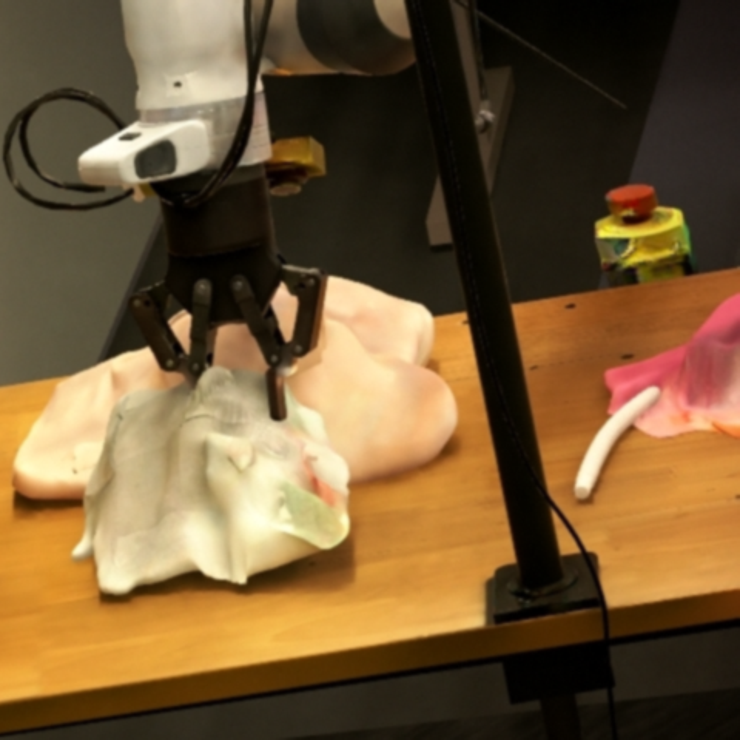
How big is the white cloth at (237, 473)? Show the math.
True size ≈ 18.6 cm
Edge pixels: (86, 487), (346, 464)
Size in the image = √((346 - 86)² + (487 - 464)²) = 261 px
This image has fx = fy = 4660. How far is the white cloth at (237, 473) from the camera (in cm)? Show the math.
Depth = focal length × true size / size in the image = 4660 × 18.6 / 261 = 332.1 cm
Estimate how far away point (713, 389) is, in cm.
330.3
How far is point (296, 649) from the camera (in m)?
3.05
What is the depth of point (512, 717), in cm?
496.6
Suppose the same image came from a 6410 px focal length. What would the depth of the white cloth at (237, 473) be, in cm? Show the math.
Depth = focal length × true size / size in the image = 6410 × 18.6 / 261 = 456.8 cm
